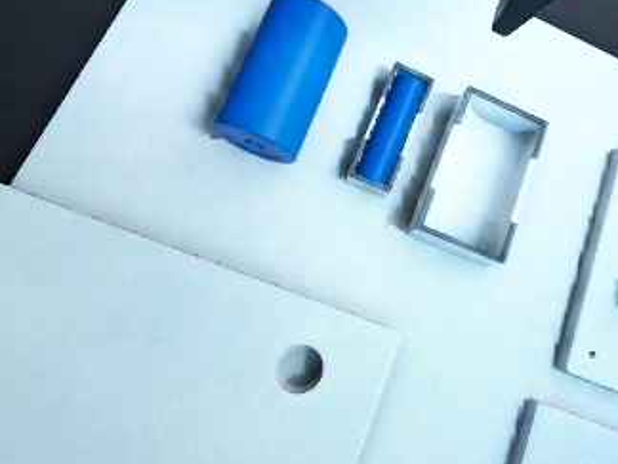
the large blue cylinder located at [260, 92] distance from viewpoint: 17 cm.
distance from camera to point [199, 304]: 18 cm.
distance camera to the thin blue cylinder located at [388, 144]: 19 cm.
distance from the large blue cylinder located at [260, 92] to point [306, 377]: 11 cm.
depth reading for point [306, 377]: 19 cm.
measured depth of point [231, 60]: 21 cm.
